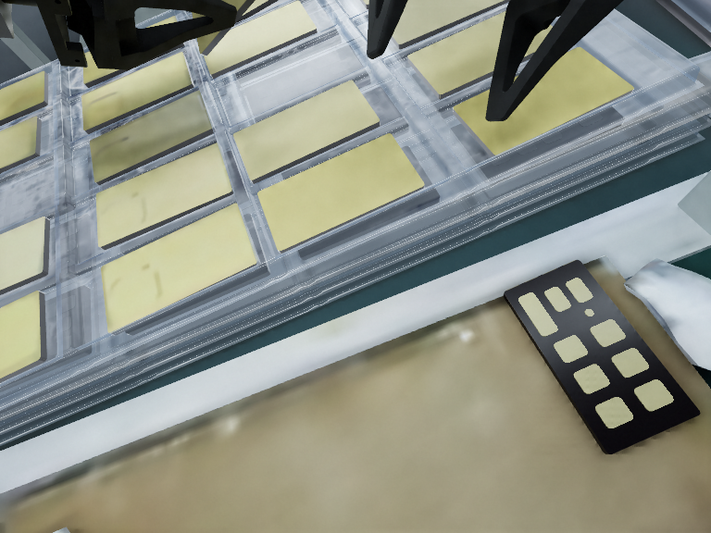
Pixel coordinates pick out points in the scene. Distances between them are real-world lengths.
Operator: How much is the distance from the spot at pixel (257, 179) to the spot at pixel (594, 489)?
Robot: 10.8 inches
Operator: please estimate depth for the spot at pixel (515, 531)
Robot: 8.0 inches
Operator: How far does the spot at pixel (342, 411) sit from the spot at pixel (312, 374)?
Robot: 1.2 inches
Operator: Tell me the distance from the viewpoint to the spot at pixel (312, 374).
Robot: 10.2 inches
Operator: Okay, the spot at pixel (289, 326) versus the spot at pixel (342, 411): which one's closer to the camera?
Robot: the spot at pixel (342, 411)
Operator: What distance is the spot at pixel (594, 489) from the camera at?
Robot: 8.0 inches
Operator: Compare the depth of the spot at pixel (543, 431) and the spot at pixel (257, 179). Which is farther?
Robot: the spot at pixel (257, 179)
